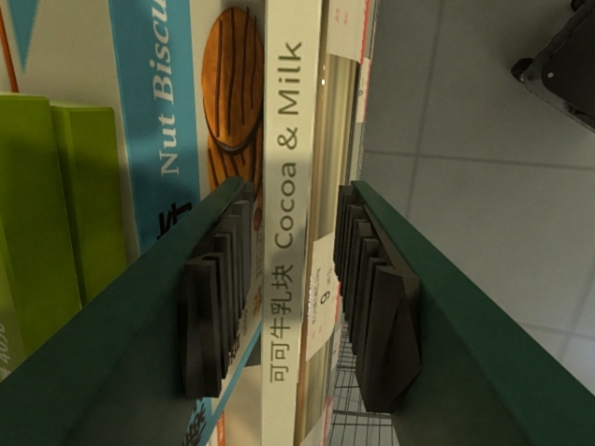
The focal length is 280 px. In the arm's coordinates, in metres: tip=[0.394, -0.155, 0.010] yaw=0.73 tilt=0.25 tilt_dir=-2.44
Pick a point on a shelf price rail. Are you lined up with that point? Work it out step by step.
Shelf price rail: pixel (323, 200)
Spot straight below the gripper: (303, 208)
Error right in the picture ≈ -0.002 m
Error up in the picture ≈ -0.019 m (measured parallel to the ground, though from here the point appears above the landing spot)
Picture right, in the arm's axes = (cos(yaw), sin(yaw)) = (cos(0.73), sin(0.73)) = (0.745, 0.667)
Picture up, in the arm's axes = (-sin(yaw), cos(yaw)) = (-0.667, 0.745)
Move = error right × picture right + error up × picture up = -0.002 × (0.745, 0.667) + (-0.019) × (-0.667, 0.745) = (0.011, -0.015) m
Target = tip + move = (0.394, -0.155) + (0.011, -0.015) = (0.405, -0.170) m
Length of the move = √(0.011² + (-0.015)²) = 0.019 m
Lined up (within 0.02 m)? 0.019 < 0.02, so yes
